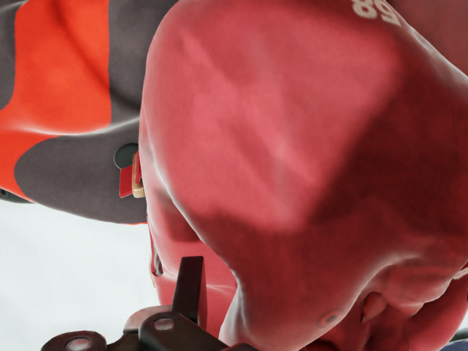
Q: Specify the displacement of the fingertips to point [17, 6], resolved along the gripper's left-right, up-down and forward-back axes.
A: 109 millimetres left; 88 millimetres up; 20 millimetres forward
Q: Specify the displacement of the fingertips to point [63, 193], resolved along the gripper's left-right, up-down and forward-back axes.
A: 115 millimetres left; 6 millimetres up; 63 millimetres forward
Q: Specify the displacement of the fingertips to point [0, 141], resolved along the gripper's left-right, up-down and forward-back axes.
A: 140 millimetres left; 32 millimetres up; 59 millimetres forward
